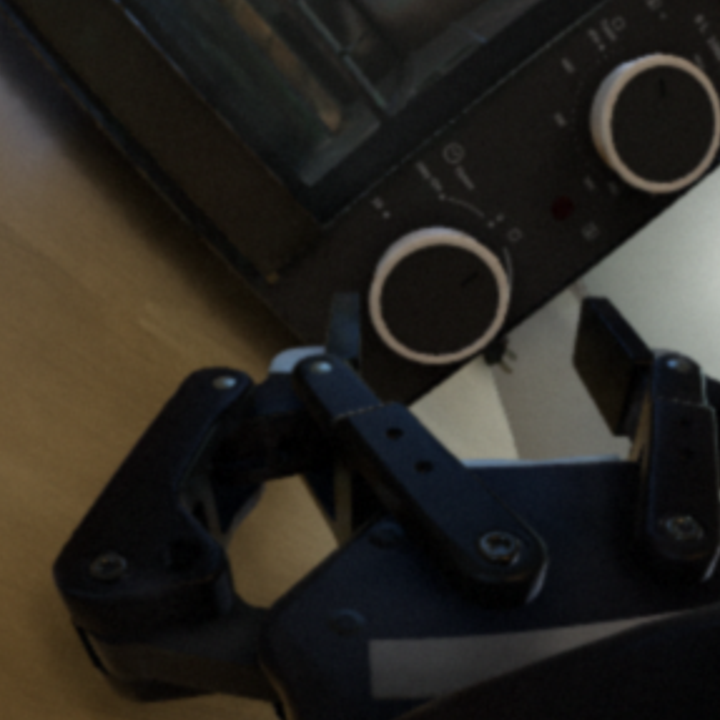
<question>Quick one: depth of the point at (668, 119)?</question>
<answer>15.9 cm</answer>
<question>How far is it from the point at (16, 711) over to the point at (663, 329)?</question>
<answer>163.7 cm</answer>
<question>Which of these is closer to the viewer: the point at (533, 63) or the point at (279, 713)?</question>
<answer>the point at (279, 713)</answer>
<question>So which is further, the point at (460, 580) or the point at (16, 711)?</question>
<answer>the point at (16, 711)</answer>
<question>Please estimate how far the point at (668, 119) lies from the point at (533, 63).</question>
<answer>4.5 cm</answer>
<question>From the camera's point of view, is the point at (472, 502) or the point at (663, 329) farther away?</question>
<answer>the point at (663, 329)</answer>
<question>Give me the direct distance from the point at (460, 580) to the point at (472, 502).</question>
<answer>1.2 cm</answer>
